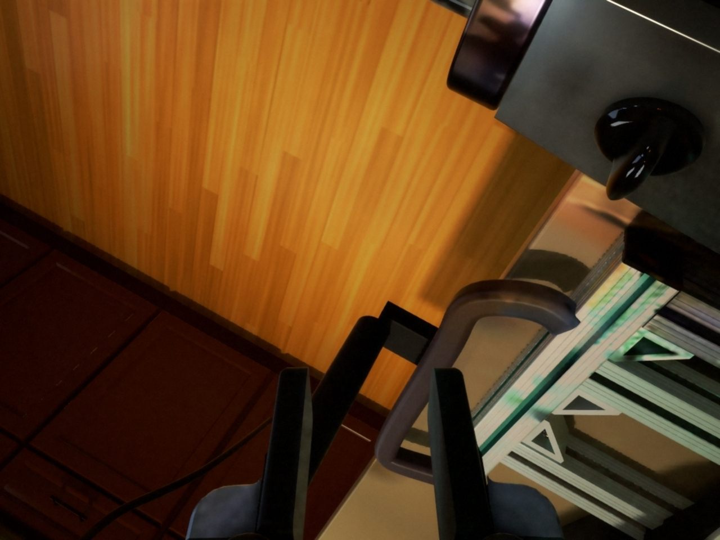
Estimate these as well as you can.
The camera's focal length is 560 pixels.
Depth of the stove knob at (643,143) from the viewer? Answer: 0.8 ft.
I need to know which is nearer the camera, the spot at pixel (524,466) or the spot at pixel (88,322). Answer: The spot at pixel (524,466).
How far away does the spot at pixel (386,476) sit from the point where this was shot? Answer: 2.2 ft.
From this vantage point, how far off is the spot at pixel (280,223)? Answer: 5.4 ft.
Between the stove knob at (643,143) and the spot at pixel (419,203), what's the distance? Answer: 3.9 ft.
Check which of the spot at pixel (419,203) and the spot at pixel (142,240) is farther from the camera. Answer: The spot at pixel (142,240).
